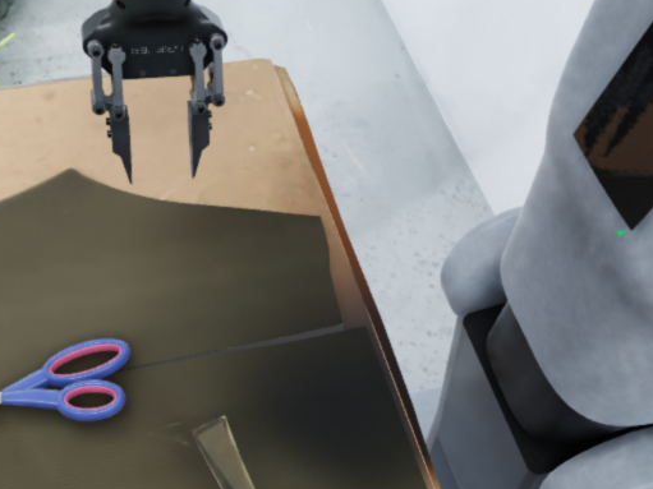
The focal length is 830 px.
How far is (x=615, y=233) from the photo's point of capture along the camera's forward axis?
1.512 feet

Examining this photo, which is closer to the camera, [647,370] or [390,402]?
[647,370]

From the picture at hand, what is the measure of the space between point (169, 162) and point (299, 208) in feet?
0.426

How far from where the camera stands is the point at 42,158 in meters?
0.756

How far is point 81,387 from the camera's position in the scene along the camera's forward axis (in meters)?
0.617

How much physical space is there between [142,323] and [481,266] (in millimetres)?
290

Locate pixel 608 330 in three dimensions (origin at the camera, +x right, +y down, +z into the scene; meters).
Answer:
(0.172, 0.053, 0.514)

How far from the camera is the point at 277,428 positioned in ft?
2.080

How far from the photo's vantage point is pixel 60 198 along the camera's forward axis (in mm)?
731

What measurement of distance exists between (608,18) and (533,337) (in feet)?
0.777

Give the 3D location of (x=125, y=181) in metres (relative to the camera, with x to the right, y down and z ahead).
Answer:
(-0.183, -0.057, 0.754)

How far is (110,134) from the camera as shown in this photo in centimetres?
58.1

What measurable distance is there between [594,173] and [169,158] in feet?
1.403

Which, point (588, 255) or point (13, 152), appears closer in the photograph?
point (588, 255)

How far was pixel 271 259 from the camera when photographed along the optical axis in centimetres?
72.5

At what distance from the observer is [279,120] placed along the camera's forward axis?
82.6 centimetres

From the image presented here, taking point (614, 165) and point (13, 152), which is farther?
point (13, 152)

